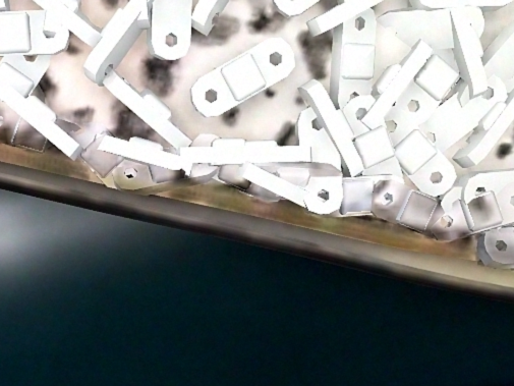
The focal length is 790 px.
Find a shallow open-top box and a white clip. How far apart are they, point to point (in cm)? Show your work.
Shallow open-top box: pixel (495, 281), depth ≈ 15.1 cm
White clip: pixel (246, 79), depth ≈ 14.8 cm
Gap across the image ≈ 6.1 cm
Depth gap = 15.1 − 14.8 = 0.3 cm
Distance = √(gap across the image² + depth gap²) = √(6.1² + 0.3²) = 6.1 cm
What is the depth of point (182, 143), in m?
0.15
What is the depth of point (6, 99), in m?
0.15
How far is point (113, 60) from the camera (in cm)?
14.8
